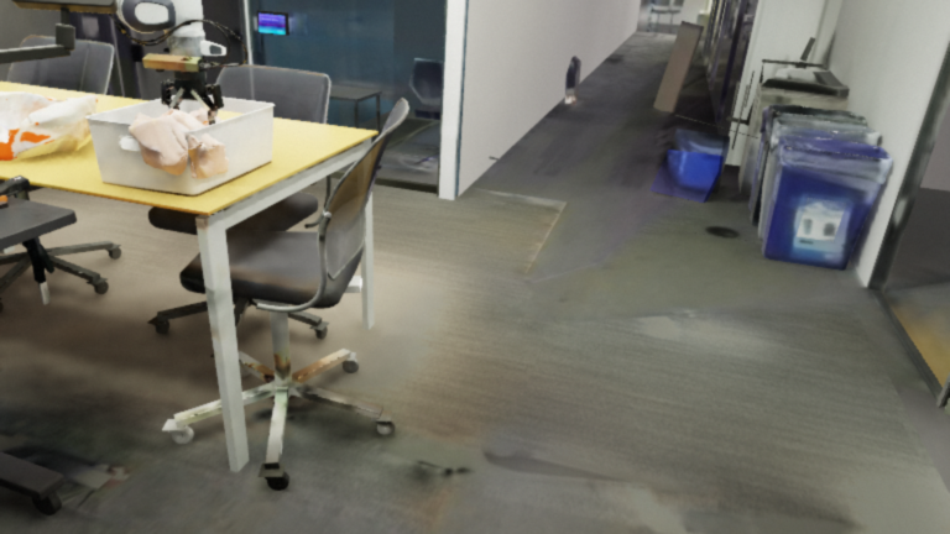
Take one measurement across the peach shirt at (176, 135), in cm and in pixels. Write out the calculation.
Real size: about 14.2 cm
Edges: (174, 109), (181, 172)
Apparent size = sqrt((181 - 174)^2 + (172 - 109)^2) = 63 px
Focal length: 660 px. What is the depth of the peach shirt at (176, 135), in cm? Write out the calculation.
Distance from the camera = focal length * real size / apparent size = 660 * 14.2 / 63 = 148.8 cm
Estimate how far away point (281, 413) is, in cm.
185.3
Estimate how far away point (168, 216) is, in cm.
213.4
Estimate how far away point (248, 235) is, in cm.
195.3
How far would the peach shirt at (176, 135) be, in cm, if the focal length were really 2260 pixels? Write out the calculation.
Distance from the camera = focal length * real size / apparent size = 2260 * 14.2 / 63 = 509.4 cm
